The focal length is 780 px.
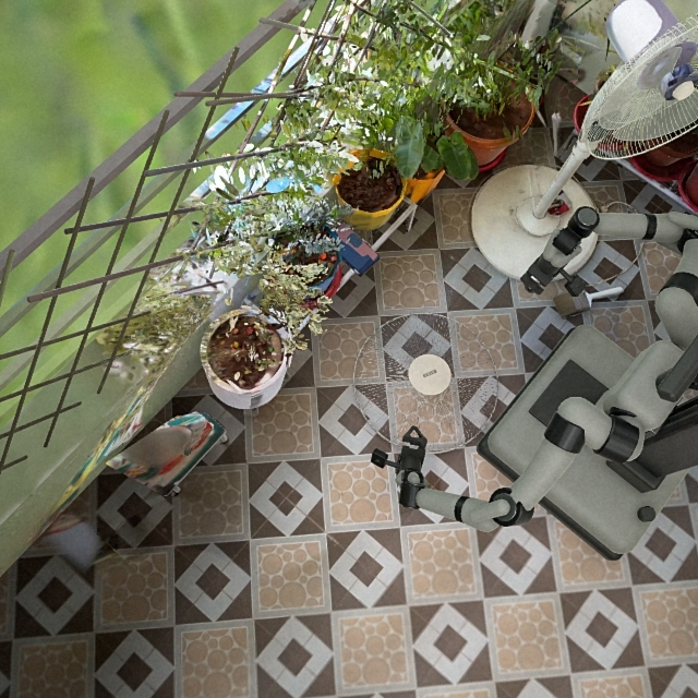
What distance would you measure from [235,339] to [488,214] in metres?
0.945

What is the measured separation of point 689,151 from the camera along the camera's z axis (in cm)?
227.5

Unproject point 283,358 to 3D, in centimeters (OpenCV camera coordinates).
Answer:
(-17.3, 2.4, 204.1)

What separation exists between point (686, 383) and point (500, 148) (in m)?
1.099

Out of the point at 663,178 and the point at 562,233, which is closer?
the point at 562,233

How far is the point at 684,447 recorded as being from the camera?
1.762 m

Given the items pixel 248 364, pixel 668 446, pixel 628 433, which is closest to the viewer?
pixel 628 433

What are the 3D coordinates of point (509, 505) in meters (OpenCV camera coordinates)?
(0.364, 0.354, 1.759)

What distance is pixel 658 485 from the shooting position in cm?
198.8

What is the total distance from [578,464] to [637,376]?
443 mm

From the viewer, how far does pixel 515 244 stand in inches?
95.72

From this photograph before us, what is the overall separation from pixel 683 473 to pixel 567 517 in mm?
329

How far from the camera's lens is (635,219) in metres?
1.897

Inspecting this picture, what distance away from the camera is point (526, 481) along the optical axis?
5.712 ft

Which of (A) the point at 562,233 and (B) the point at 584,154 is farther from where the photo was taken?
(B) the point at 584,154

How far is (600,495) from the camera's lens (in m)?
2.056

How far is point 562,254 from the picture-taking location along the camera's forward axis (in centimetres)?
193.8

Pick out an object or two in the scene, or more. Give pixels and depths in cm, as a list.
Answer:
- metal plant stand [628,168]: 239.3 cm
- potted plant [469,167]: 214.7 cm
